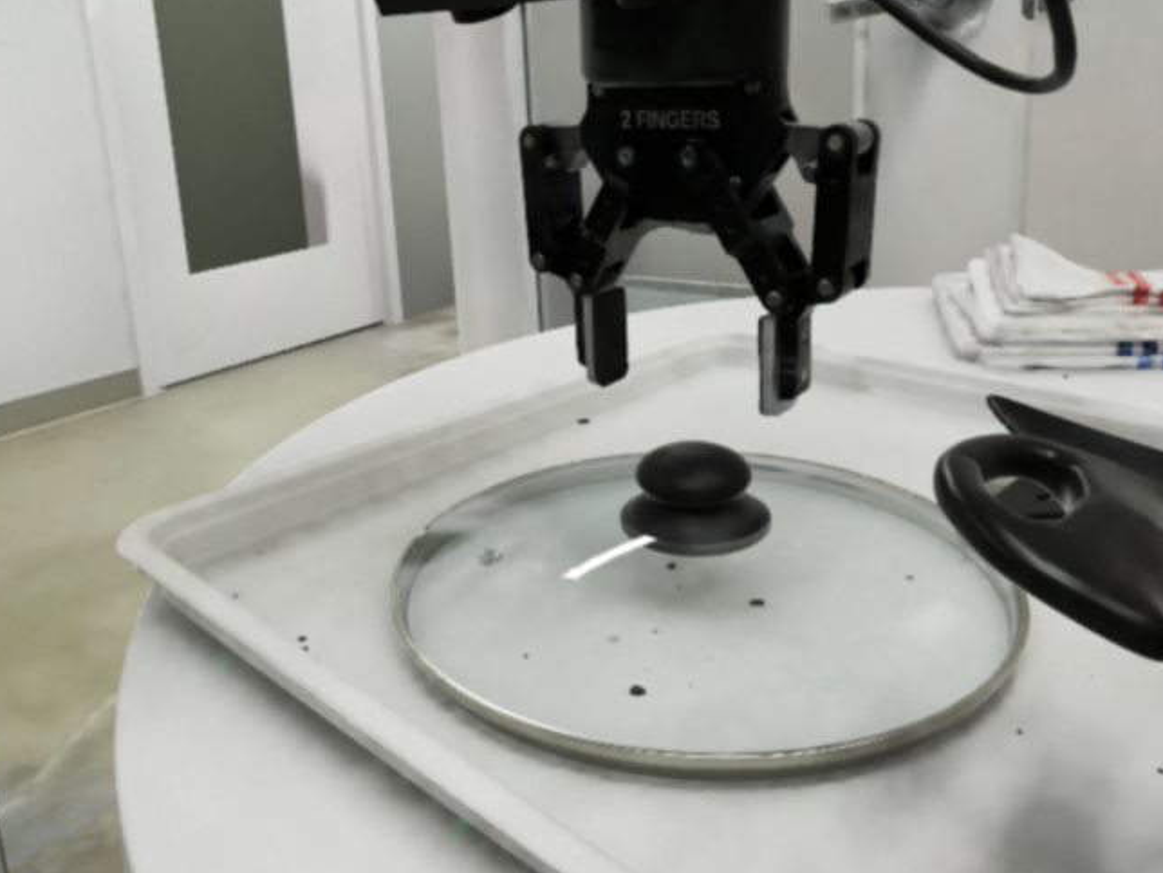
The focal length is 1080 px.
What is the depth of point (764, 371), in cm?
38.4
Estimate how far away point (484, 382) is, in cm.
75.2
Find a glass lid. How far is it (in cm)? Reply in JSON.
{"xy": [526, 591], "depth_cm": 39.5}
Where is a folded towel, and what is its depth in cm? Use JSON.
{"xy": [1115, 309], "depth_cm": 69.2}
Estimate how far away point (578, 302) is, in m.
0.433
